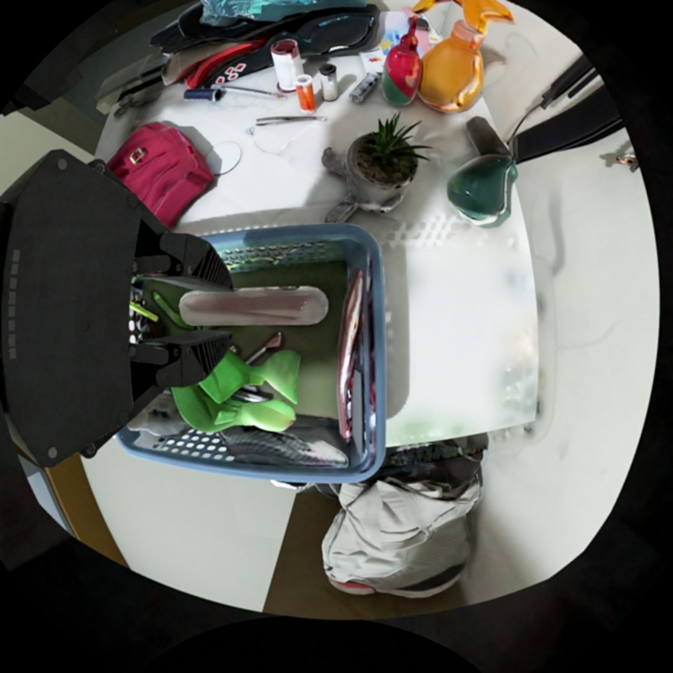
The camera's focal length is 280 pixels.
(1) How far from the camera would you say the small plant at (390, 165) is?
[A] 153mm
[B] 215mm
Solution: B
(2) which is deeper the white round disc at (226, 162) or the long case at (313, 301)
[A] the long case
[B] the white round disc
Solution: B
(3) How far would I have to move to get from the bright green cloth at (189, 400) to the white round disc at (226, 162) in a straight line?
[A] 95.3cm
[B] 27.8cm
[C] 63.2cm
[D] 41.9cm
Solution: B
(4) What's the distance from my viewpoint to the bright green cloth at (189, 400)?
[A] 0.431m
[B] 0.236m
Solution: B
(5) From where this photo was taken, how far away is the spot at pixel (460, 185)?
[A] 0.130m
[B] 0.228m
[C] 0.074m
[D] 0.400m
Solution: B
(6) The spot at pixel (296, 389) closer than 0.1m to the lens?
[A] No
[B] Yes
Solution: A
